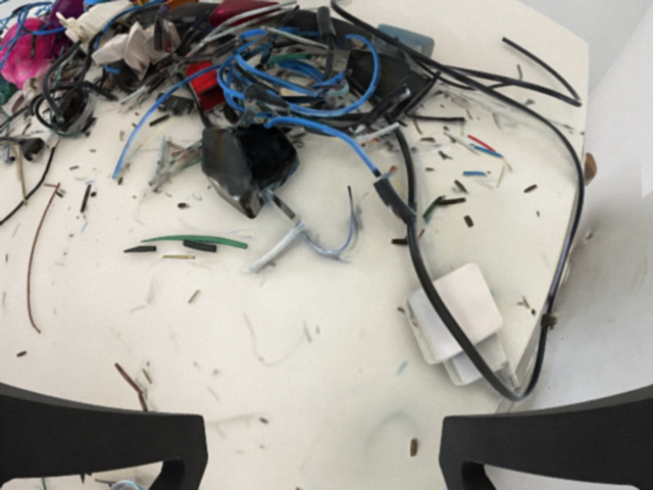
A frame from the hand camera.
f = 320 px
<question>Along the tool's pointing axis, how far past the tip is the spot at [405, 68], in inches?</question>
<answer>4.4</answer>
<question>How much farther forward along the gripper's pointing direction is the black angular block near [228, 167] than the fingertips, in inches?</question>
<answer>3.4</answer>
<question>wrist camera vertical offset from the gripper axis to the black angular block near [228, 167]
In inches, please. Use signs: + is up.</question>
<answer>4.1</answer>
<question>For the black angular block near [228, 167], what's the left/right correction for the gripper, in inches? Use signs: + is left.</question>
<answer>2.1</answer>
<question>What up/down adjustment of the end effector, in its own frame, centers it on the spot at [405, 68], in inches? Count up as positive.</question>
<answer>7.7</answer>
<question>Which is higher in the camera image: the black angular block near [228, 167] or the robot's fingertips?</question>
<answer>The black angular block near [228, 167].</answer>
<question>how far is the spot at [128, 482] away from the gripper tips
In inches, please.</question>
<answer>5.2</answer>
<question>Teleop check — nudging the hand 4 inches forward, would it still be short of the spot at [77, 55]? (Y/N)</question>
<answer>Y.</answer>
